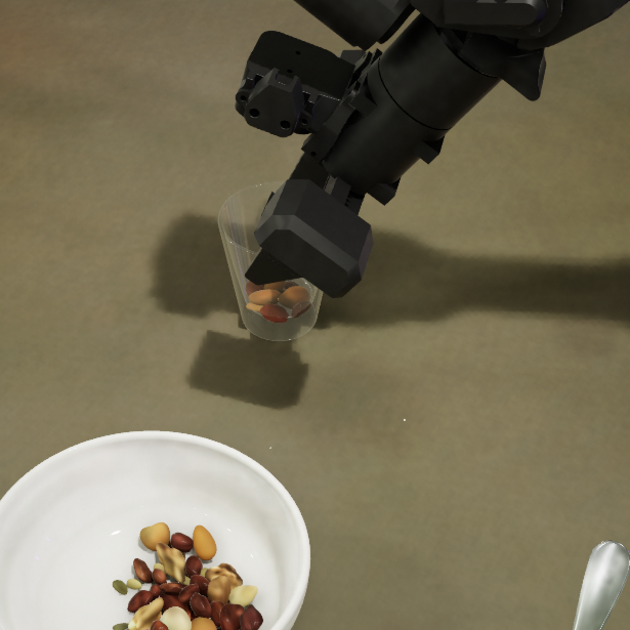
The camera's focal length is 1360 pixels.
depth of the spoon at pixel <605, 572> -> 584 mm.
I want the one farther from the camera, the surface at <200, 345> or the raisin at pixel <185, 595>. -> The surface at <200, 345>.
Estimate the distance from the camera to the cranberry at pixel <224, 619>. -> 694 mm.
The surface at <448, 49> is it farther from camera than the surface at <116, 197>? Reply YES or NO. -> NO.
Check: the surface at <308, 29> nearer than 2900 mm to camera? Reply YES or NO. -> YES.
Estimate how far from the lens the surface at <615, 47> is. -> 1174 mm.
